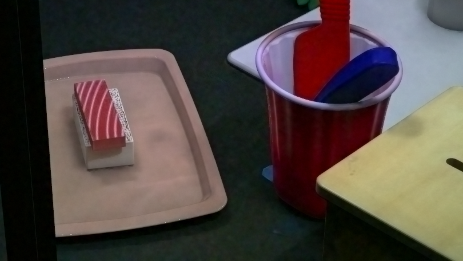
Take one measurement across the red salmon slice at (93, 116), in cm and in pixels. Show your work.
Actual size ~ 2.6 cm
Endpoints: (82, 120), (115, 109)
Size in pixels = sqrt((115 - 82)**2 + (120 - 109)**2) = 35 px
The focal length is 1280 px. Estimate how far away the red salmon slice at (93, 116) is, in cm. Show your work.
Distance = focal length * actual size / size in pixels = 1280 * 2.6 / 35 = 95.1 cm
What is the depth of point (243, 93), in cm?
104.5
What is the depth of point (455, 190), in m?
0.76
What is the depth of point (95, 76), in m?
1.06
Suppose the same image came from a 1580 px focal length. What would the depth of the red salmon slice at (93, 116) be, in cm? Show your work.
Distance = focal length * actual size / size in pixels = 1580 * 2.6 / 35 = 117.4 cm
